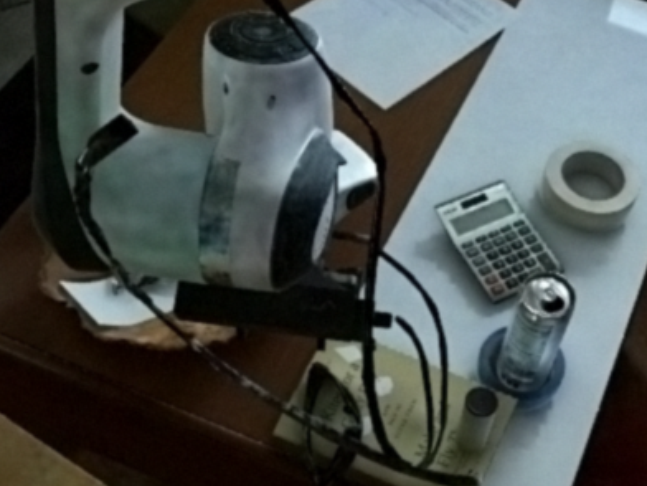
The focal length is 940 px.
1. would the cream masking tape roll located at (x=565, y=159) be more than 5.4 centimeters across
Yes.
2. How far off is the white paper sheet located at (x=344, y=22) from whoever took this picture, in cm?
About 129.6 centimeters.
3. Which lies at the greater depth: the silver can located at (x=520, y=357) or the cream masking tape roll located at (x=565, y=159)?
The cream masking tape roll.
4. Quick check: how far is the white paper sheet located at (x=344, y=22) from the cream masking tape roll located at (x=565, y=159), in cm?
About 38.7 centimeters.
